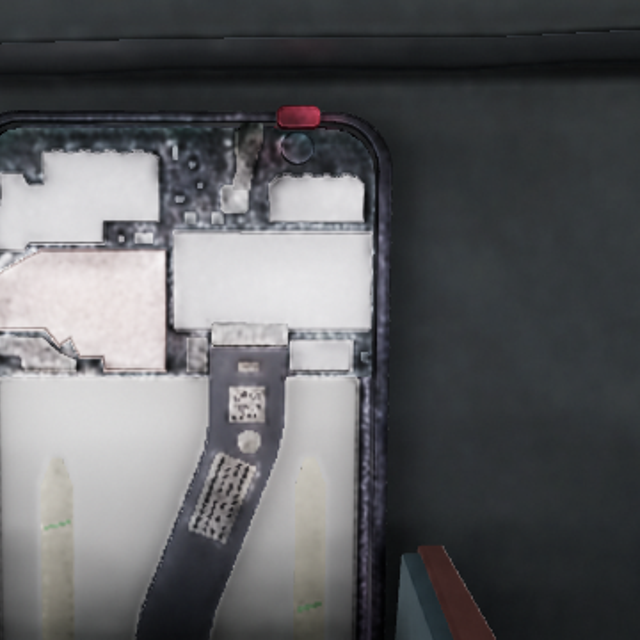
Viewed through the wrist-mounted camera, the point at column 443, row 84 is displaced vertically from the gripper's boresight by 8.5 centimetres up.
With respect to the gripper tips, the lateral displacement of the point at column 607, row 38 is 6.9 centimetres right.
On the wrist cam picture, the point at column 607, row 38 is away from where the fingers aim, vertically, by 9.3 centimetres up.
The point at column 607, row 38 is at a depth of 14.7 centimetres.
